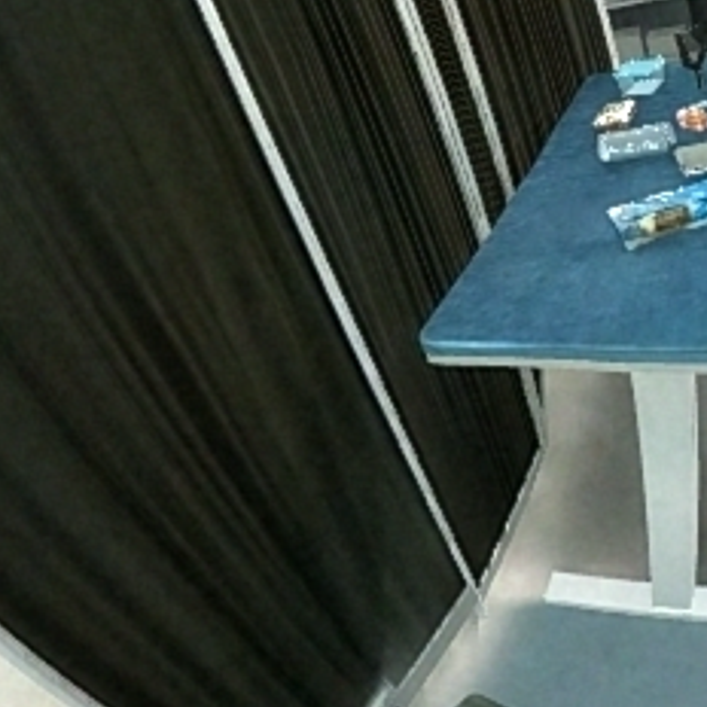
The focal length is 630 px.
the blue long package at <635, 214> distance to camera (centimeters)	79.6
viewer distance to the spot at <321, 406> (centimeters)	81.2
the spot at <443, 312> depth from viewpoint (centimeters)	88.6
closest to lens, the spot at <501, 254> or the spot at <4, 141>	spot at <4, 141>
